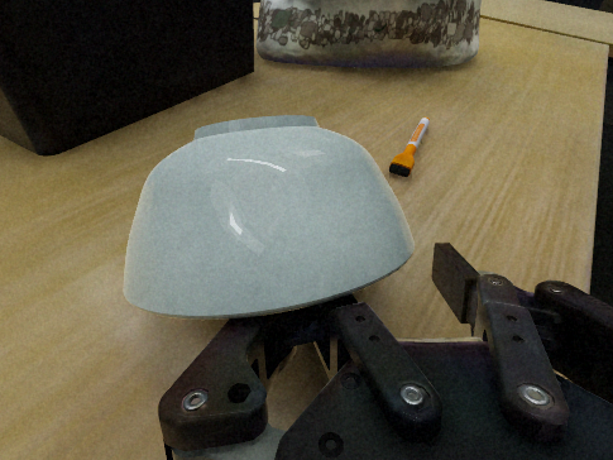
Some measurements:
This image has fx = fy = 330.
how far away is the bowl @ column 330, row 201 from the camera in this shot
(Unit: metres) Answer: I'd say 0.107 m.
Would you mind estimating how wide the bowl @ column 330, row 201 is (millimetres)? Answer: Just about 99 mm.
